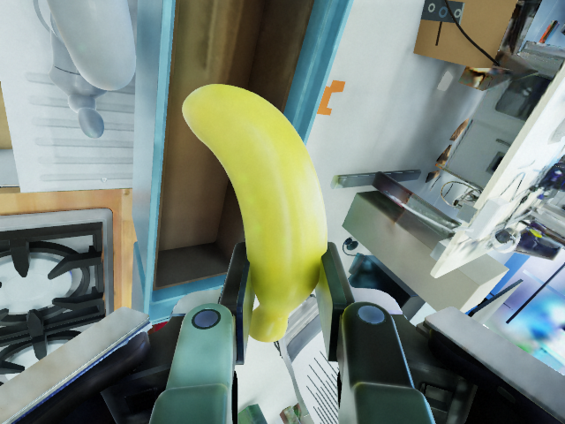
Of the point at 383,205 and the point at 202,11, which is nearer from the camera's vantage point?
the point at 202,11

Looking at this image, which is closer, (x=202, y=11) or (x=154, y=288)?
(x=202, y=11)

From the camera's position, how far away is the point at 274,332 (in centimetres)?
11.3

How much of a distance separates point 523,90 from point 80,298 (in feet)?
6.531

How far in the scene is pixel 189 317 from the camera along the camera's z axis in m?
0.072

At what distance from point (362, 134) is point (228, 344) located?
1422 millimetres

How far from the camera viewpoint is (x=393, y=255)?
58.26 inches

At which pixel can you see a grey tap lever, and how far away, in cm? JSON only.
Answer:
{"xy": [78, 86], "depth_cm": 21.2}

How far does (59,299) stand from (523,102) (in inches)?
78.57

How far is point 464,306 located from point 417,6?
3.893ft

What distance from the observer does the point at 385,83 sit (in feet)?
4.188

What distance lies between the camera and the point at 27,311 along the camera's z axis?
33.3 centimetres

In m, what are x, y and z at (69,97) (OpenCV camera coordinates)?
(-0.154, -0.082, 0.220)

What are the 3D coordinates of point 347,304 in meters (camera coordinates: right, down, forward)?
(0.017, 0.024, 0.081)

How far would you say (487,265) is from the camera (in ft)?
4.353

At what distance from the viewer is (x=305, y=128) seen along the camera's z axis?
0.208 m

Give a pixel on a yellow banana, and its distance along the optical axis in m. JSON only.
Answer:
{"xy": [260, 177], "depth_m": 0.090}

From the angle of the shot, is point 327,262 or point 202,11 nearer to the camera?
point 327,262

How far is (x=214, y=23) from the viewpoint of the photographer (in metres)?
0.196
